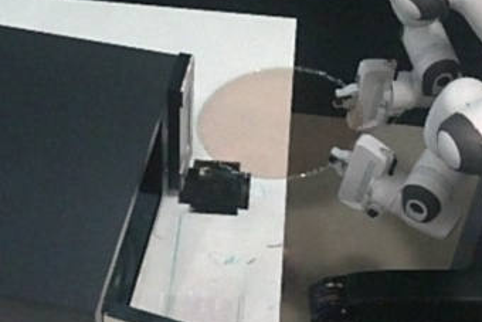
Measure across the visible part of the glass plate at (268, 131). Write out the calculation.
Real size: about 36.6 cm
Edges: (195, 123), (362, 123)
Size in pixels = 362 - 195 = 167 px
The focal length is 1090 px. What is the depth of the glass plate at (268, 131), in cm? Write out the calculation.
Depth = focal length * real size / size in pixels = 1090 * 36.6 / 167 = 238.9 cm
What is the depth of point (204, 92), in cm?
248.8
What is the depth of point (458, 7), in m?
2.021
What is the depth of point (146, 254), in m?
2.122
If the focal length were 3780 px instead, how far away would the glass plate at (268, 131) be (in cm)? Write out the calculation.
Depth = focal length * real size / size in pixels = 3780 * 36.6 / 167 = 828.4 cm
